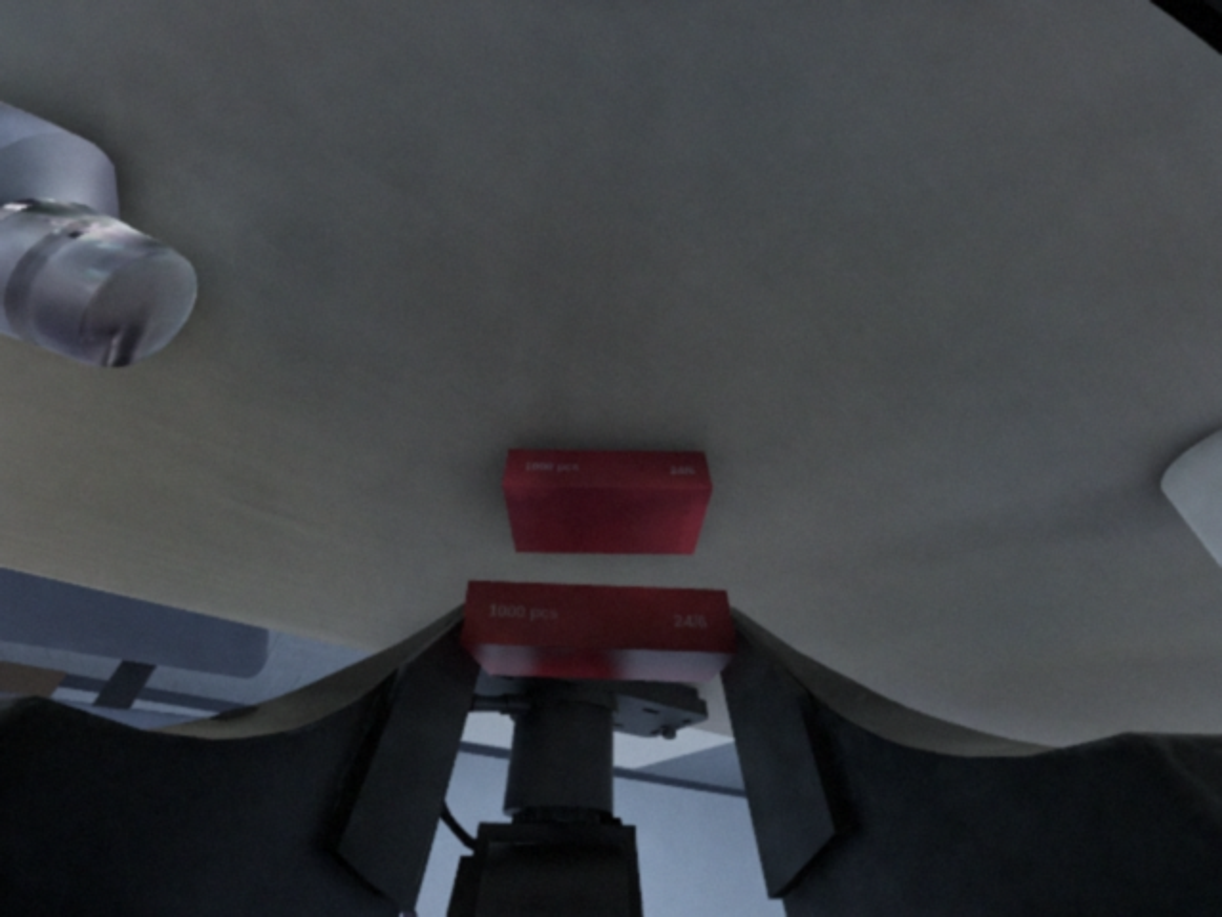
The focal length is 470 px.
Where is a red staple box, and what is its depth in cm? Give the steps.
Location: (585, 648)
Opposite edges: (462, 626), (734, 636)
Apparent size = sqrt((734 - 462)^2 + (636 - 626)^2) = 272 px
Actual size: about 7.0 cm
Distance = focal length * actual size / apparent size = 470 * 7.0 / 272 = 12.1 cm
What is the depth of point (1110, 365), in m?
0.14
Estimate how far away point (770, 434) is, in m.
0.16
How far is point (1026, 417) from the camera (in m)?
0.15
